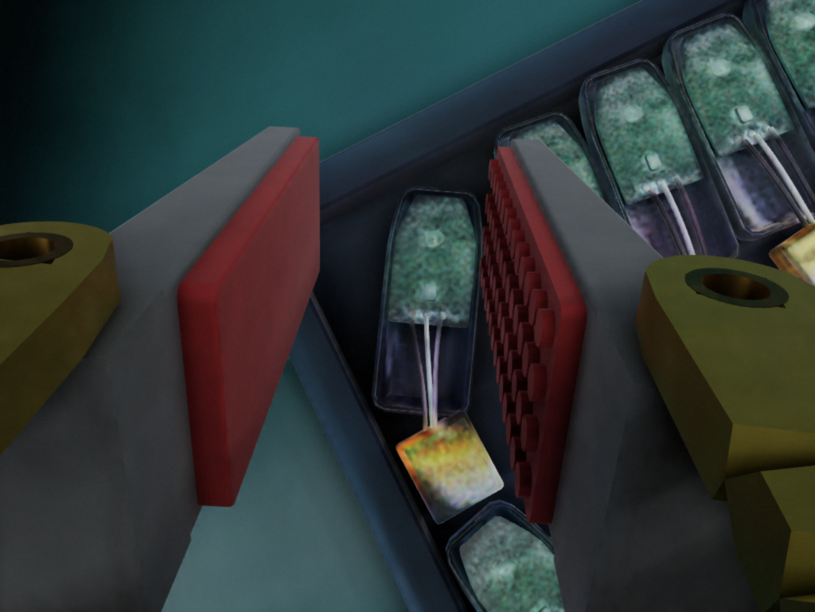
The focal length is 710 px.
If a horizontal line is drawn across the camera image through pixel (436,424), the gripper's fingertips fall above it.
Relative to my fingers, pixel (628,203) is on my right.
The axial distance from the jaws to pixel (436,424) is 13 millimetres.
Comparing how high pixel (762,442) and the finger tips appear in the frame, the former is lower.
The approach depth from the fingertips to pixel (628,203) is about 38 millimetres.
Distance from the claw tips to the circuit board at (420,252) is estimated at 38 millimetres.
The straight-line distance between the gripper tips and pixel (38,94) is 117 millimetres.
